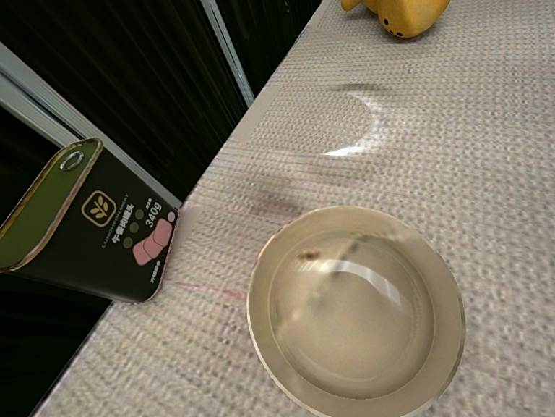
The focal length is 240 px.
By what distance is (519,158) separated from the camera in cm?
20.8

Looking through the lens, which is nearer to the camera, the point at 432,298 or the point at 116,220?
the point at 432,298

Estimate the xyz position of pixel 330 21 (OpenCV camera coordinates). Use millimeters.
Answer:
(101, -355, 447)

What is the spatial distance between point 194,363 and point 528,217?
0.939 ft

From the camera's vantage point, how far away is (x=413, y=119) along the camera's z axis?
264 millimetres

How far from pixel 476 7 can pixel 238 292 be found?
1.674 ft

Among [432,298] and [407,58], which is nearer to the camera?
[432,298]

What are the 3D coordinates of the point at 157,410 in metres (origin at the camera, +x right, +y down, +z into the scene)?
(-0.091, 0.154, 0.179)

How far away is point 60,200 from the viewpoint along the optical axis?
0.555ft

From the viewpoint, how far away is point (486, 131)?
0.231m

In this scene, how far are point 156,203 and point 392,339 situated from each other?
240mm

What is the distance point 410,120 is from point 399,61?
0.122 metres

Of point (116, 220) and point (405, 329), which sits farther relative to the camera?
point (116, 220)

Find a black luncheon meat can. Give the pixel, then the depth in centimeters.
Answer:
(115, 212), 19.8 centimeters

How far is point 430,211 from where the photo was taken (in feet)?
0.669

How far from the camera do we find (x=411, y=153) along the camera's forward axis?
24.0 cm

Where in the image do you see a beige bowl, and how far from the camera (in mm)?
[346, 350], 160 mm

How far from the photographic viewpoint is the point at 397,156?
0.243m

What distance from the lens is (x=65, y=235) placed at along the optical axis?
0.159m
